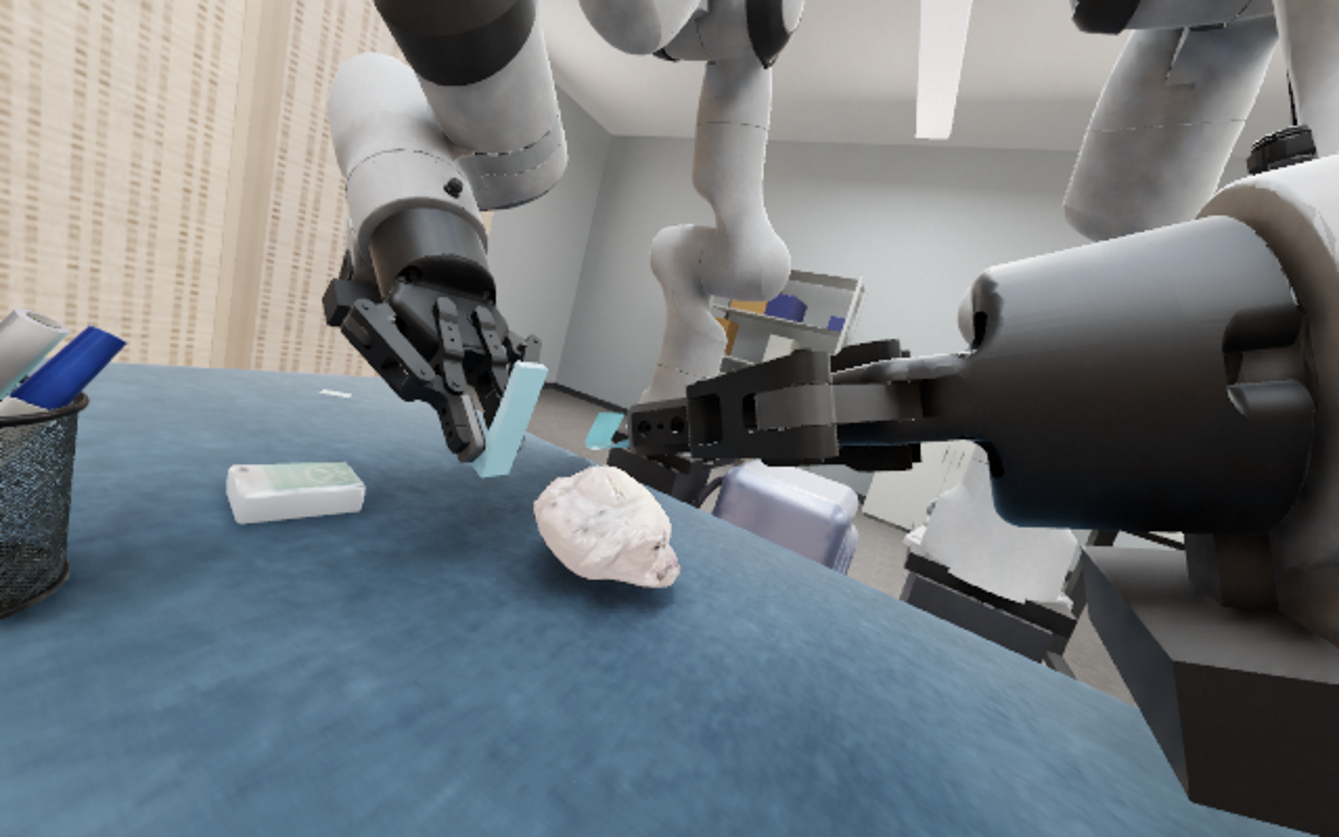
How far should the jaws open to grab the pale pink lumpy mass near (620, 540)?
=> ~4 inches
